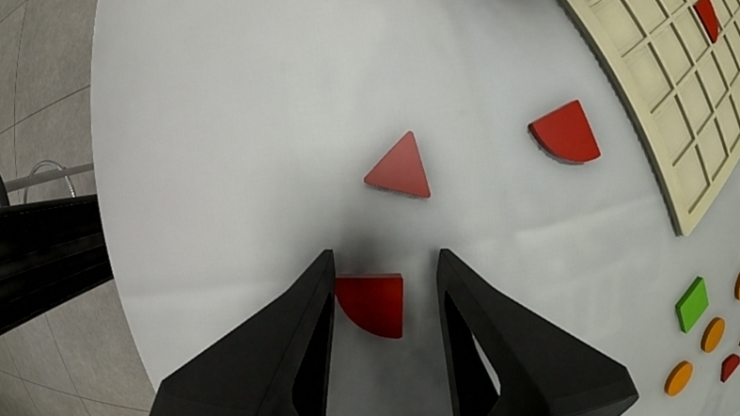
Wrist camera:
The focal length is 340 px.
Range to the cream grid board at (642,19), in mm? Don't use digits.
one hundred eighteen millimetres
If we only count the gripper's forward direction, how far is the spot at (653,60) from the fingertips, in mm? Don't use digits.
forty-seven millimetres
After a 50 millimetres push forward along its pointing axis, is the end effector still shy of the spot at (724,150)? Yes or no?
no
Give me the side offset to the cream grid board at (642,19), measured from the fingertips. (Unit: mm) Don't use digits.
one hundred thirty millimetres to the right
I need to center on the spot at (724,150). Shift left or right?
right
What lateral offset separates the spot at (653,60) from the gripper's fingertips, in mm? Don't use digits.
one hundred thirty-three millimetres to the right
